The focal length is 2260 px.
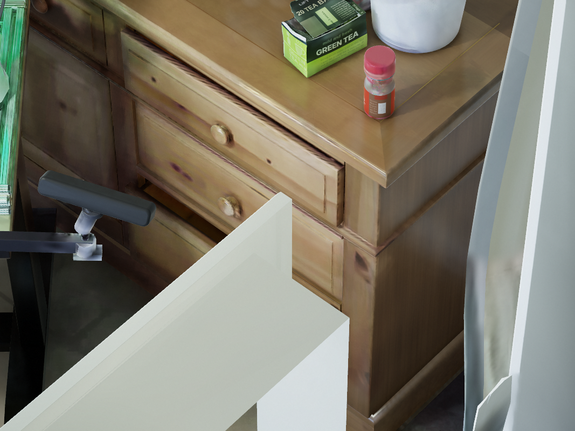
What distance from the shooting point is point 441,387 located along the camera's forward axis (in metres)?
4.625

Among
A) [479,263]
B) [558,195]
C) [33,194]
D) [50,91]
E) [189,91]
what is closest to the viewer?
[558,195]

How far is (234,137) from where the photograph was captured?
13.566 ft

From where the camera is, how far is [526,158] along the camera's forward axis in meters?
3.052

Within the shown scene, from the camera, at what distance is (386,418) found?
4.482m

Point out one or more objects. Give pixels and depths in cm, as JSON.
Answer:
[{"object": "seasoning bottle", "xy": [381, 97], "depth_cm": 385.4}, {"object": "green tea box", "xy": [333, 41], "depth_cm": 394.6}]

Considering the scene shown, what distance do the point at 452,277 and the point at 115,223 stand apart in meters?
0.755

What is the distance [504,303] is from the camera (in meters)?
3.299

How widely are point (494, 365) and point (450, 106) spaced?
0.655 m

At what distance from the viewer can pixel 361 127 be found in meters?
3.889

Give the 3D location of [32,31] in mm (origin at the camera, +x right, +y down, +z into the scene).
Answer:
(-506, -365, 4480)

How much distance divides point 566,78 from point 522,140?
461 mm

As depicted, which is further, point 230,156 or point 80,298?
point 80,298

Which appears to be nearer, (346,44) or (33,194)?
(346,44)

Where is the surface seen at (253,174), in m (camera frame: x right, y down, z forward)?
(-0.064, -0.075, 4.185)

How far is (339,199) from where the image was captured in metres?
4.036

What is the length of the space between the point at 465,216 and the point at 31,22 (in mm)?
937

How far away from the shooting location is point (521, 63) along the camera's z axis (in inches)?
112.89
